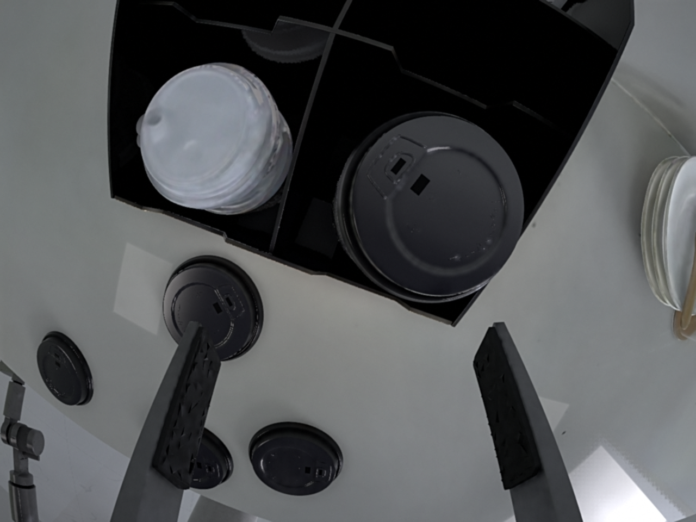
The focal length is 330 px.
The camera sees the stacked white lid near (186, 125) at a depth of 16.1 cm.
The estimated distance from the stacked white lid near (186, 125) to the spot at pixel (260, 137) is 4.4 cm.
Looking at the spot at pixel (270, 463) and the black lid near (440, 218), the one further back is the spot at pixel (270, 463).
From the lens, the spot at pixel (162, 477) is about 6.8 cm away.
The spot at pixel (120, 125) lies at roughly 16.9 cm from the camera.
